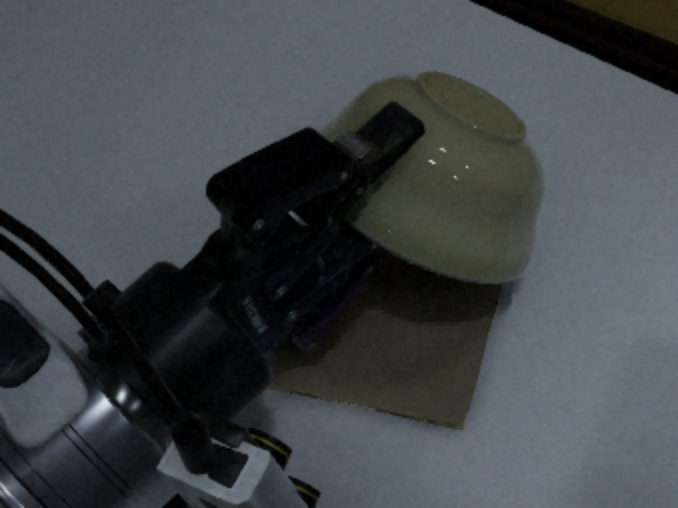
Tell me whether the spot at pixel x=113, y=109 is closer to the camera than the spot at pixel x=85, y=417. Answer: no
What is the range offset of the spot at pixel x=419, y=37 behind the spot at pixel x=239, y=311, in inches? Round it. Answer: 8
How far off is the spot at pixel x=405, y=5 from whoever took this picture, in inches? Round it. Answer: 26
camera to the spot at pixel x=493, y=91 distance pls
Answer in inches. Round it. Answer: 24
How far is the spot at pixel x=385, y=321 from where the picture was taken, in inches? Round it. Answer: 21
